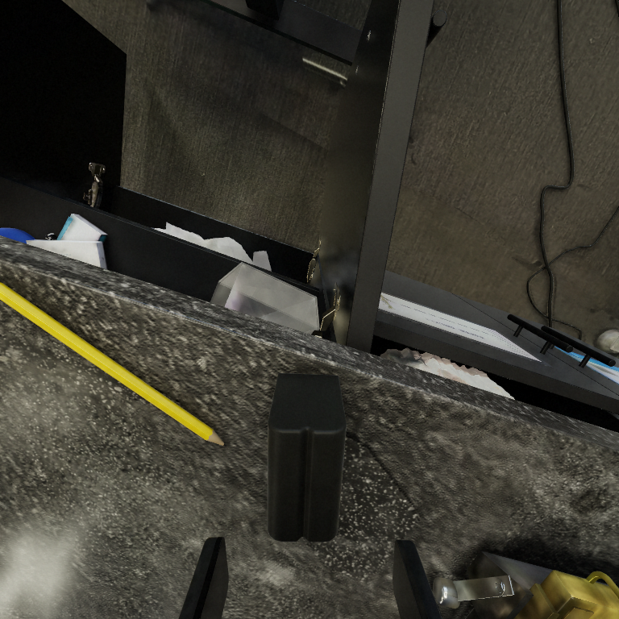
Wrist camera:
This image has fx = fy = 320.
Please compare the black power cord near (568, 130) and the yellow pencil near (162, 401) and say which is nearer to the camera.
the yellow pencil

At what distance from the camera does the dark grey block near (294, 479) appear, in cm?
about 15.6cm

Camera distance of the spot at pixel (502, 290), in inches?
about 42.1in

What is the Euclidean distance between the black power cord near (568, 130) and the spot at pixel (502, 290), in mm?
about 484mm

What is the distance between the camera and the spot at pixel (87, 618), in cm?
about 27.8cm

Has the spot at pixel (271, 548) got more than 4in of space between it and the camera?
yes

